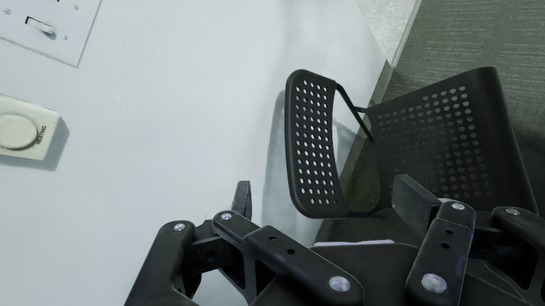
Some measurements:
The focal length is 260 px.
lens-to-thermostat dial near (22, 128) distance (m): 0.34
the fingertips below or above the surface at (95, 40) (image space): below
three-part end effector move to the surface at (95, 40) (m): 0.30 to the left, 0.11 up and 0.29 forward
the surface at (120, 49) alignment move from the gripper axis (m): 0.28 to the left and 0.10 up
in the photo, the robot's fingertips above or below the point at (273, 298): above
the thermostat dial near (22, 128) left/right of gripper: left
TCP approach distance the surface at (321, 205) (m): 0.37
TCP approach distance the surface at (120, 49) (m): 0.31
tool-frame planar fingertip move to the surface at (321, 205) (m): 0.09 to the right and 0.23 down
